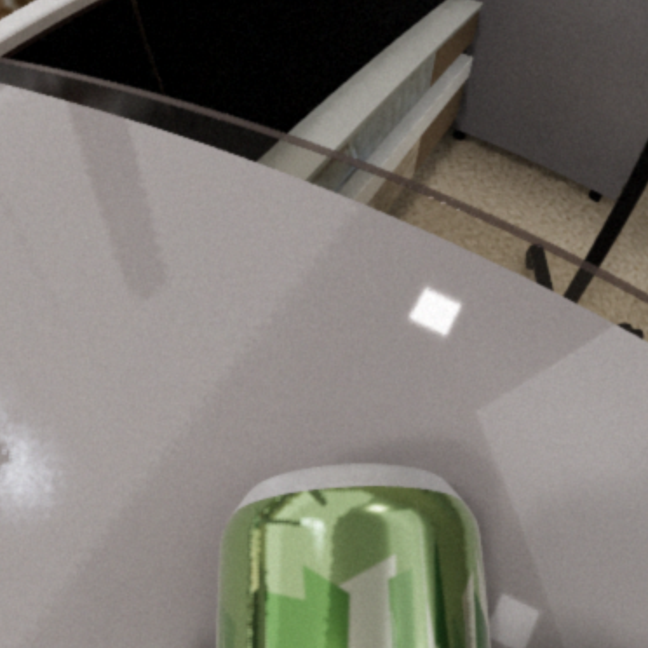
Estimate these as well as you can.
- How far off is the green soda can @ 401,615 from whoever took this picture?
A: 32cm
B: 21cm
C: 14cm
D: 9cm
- D
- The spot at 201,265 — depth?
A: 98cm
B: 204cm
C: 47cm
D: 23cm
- D
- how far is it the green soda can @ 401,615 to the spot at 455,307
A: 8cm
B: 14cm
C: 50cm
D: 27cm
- B
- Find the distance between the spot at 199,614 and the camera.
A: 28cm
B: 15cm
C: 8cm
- B
